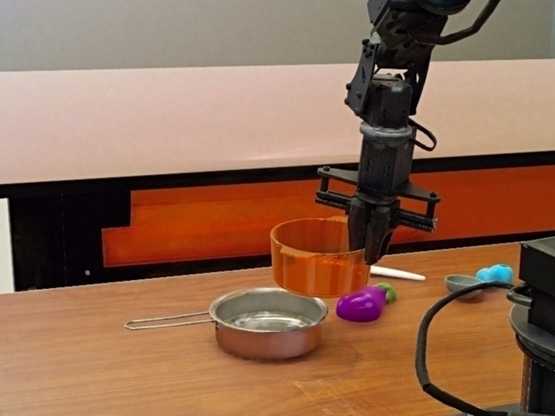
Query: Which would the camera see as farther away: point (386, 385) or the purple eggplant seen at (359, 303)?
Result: The purple eggplant seen at (359, 303)
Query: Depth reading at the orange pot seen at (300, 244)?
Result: 0.83 meters
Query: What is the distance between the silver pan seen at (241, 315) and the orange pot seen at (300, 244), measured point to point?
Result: 0.09 meters
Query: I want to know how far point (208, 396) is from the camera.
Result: 0.72 meters
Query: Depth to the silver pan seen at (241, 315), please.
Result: 0.86 meters
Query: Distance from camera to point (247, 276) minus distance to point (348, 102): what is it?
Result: 0.22 meters
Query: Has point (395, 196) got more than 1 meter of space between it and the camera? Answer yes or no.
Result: No
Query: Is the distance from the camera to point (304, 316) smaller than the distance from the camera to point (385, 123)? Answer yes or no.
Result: No
